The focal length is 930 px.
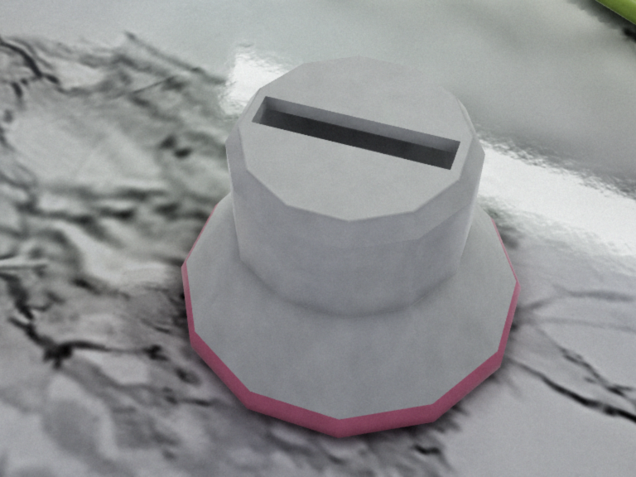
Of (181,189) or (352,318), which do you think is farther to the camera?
(181,189)

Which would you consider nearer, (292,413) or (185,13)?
(292,413)

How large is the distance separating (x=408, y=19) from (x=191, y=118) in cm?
6.7

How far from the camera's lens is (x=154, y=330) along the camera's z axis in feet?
0.617

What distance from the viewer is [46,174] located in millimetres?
216

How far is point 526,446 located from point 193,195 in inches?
3.59

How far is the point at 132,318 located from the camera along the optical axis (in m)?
0.190

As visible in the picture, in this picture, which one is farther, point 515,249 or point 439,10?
point 439,10

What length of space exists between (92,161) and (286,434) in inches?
3.36

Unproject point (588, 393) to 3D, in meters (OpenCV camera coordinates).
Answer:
(0.052, 0.030, 0.179)

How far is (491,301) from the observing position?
17.9 centimetres

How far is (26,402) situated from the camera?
178 millimetres

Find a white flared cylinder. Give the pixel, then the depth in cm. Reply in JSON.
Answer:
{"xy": [397, 309], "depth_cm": 16.4}

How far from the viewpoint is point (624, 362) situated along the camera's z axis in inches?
7.23

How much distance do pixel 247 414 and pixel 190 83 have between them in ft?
0.315

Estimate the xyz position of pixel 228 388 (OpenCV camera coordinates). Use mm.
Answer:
(-17, 29, 180)

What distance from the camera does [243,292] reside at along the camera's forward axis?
0.172 m

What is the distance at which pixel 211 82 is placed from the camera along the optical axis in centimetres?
23.6
